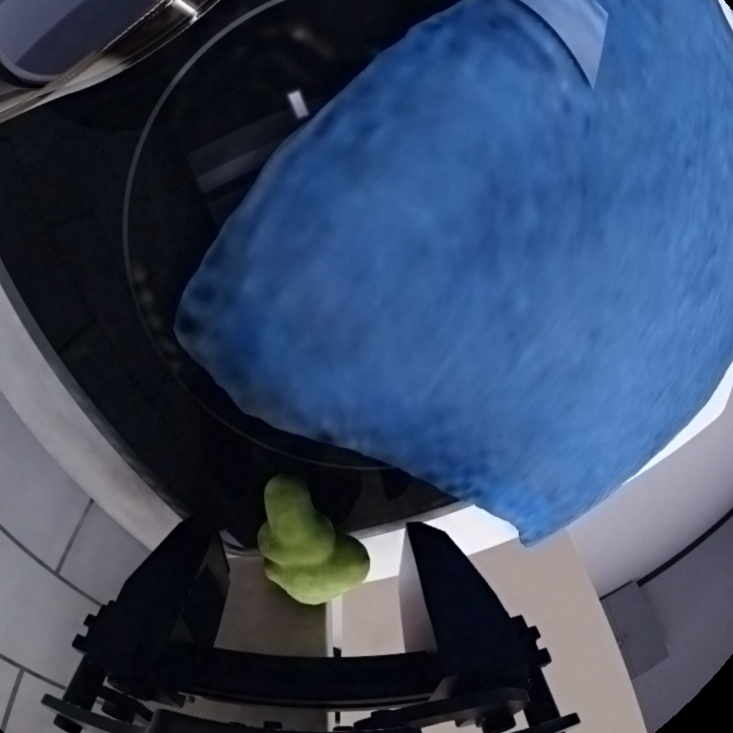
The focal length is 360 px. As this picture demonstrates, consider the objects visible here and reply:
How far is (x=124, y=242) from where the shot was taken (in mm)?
53

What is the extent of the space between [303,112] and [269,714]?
0.145m

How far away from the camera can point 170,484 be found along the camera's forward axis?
0.088m

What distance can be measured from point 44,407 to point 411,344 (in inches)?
4.21

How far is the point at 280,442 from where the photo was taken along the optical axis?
82 mm

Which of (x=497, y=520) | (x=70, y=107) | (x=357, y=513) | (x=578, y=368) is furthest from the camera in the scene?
(x=497, y=520)

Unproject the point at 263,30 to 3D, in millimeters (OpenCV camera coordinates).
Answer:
(-15, -54, 37)

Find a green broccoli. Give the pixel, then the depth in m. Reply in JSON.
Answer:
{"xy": [335, 560], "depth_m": 0.082}

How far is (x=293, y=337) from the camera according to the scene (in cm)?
4.8

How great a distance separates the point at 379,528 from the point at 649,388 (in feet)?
0.294

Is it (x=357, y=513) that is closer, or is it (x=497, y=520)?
(x=357, y=513)

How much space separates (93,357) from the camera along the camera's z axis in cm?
6.5

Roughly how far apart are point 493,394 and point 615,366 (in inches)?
1.32

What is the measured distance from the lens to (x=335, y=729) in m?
0.038

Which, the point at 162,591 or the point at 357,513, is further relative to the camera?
the point at 357,513

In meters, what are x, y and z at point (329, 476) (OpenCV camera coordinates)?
(-0.009, 0.029, 0.090)

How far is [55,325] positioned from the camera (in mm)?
59

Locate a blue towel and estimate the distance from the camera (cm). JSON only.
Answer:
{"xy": [465, 267], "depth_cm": 4.8}

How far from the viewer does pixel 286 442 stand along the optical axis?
82mm
